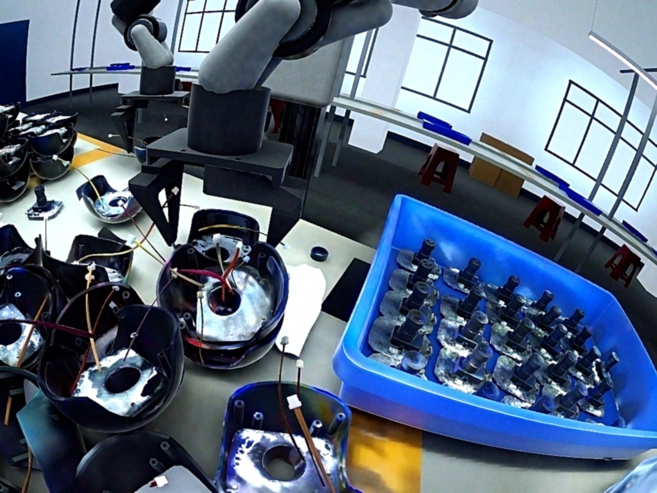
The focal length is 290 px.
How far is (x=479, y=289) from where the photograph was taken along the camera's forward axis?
27.1 centimetres

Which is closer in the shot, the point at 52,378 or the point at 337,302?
the point at 52,378

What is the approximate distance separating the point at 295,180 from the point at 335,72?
0.474m

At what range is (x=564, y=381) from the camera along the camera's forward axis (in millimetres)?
215

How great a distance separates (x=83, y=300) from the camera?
134 millimetres

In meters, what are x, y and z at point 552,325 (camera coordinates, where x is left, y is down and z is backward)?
(-0.283, 0.100, -0.284)

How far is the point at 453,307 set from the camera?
28.9 cm

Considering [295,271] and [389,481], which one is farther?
[295,271]

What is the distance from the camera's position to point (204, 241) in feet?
0.878

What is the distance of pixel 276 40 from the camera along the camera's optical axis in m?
0.134

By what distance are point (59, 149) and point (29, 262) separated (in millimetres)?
279

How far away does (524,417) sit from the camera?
119 mm

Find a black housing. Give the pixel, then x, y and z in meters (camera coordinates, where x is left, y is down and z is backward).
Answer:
(268, 283), at (0.043, 0.026, -0.205)

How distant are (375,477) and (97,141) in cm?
74.2

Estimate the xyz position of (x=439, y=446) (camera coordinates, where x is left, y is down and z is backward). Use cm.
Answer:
(-8.0, 14.4, -16.6)

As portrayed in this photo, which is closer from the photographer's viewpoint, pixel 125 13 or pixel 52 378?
pixel 52 378

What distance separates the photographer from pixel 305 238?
35.0 centimetres

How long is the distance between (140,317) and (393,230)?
0.708 ft
